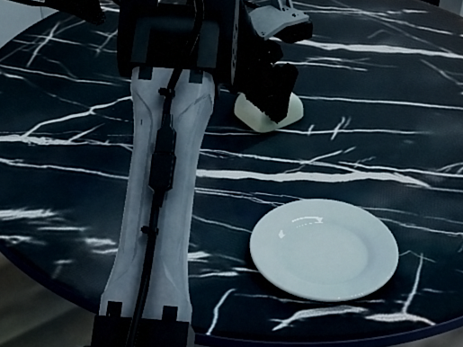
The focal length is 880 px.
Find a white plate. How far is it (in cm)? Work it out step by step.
Pixel: (281, 244)
Edges: (250, 250), (398, 250)
Apparent span = 398 - 250 = 148 px
Actual span: about 15.4 cm
Depth = focal length * actual span / apparent span = 880 * 15.4 / 148 = 91.6 cm
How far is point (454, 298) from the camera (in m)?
0.885
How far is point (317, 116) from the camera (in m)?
1.137
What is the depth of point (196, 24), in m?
0.642
